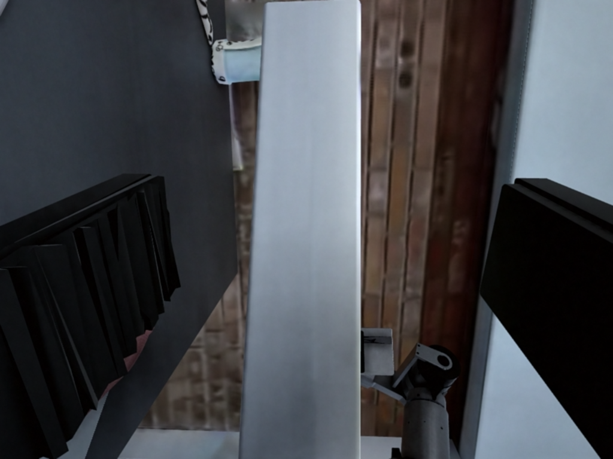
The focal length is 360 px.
Operator here: in the gripper camera, should I jog up or down to aim at the spot at (63, 30)?
up
Operator here: in the gripper camera, should I jog up or down to aim at the spot at (266, 60)?
up
Operator here: in the gripper camera, should I jog up or down to aim at the spot at (84, 17)?
up
The spot at (266, 60) is on the left or the right of the end effector?
left
After a 72 centimeters push forward along its pointing axis, is the end effector still shy of the spot at (84, 17)? Write 1 for yes and 0 for no.
0
How far left/right must the TCP travel to sit in line with the spot at (84, 17) in cm?
24.2 left
